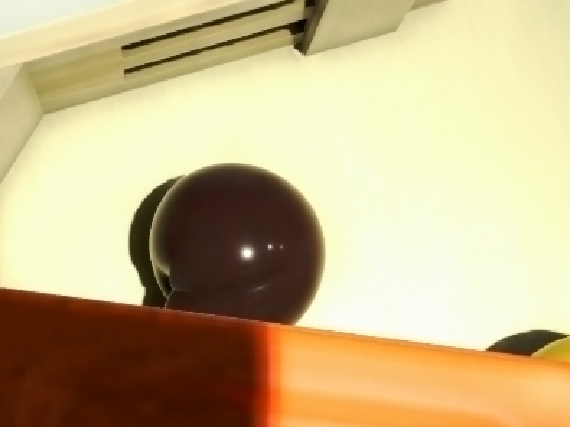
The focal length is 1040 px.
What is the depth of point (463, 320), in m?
0.322
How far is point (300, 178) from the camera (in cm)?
32.4
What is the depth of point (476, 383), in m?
0.086
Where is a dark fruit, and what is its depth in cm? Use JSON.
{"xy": [209, 219], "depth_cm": 27.2}
